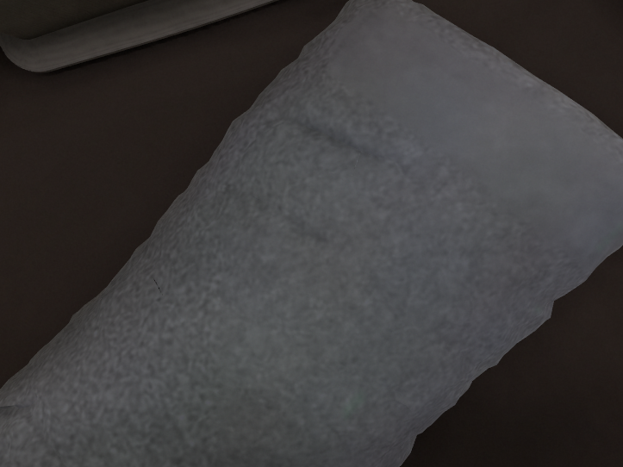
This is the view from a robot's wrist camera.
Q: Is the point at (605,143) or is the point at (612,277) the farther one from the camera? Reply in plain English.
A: My answer is the point at (612,277).
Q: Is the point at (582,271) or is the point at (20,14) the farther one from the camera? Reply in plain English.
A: My answer is the point at (20,14).
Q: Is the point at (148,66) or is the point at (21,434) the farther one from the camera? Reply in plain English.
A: My answer is the point at (148,66).
